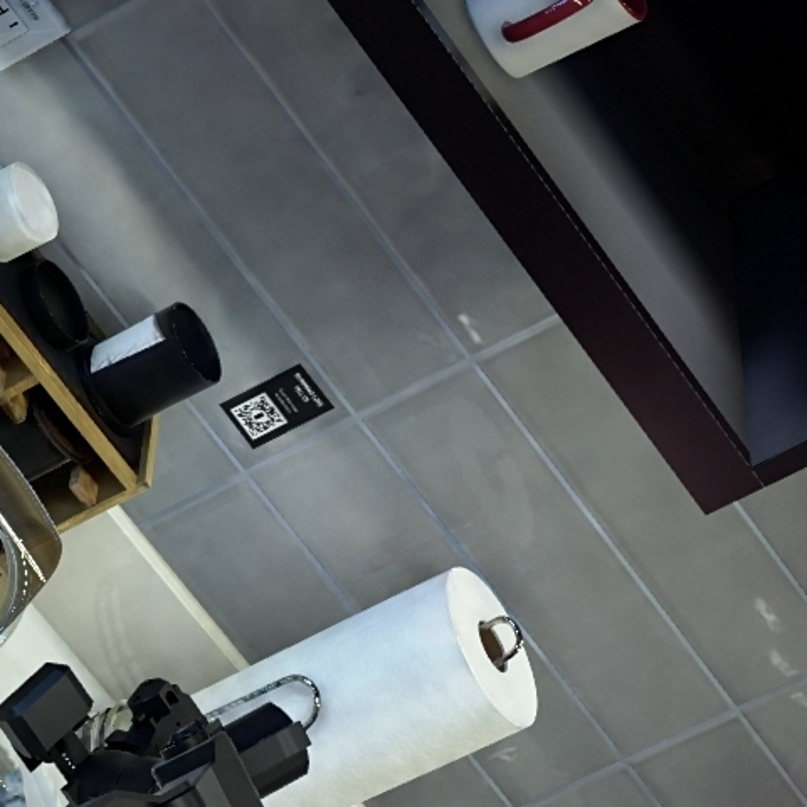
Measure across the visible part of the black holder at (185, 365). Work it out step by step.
True span ≈ 6.8 cm
Opposite edges: (129, 326), (169, 407)
Apparent span = √((169 − 129)² + (407 − 326)²) = 90 px
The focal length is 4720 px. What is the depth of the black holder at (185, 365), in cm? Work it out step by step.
Distance from the camera = focal length × true span / apparent span = 4720 × 6.8 / 90 = 356.6 cm
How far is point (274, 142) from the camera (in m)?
3.50
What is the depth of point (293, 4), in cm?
342.9
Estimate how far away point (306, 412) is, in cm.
364.1
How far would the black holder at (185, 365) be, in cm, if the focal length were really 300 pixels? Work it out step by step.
Distance from the camera = focal length × true span / apparent span = 300 × 6.8 / 90 = 22.7 cm
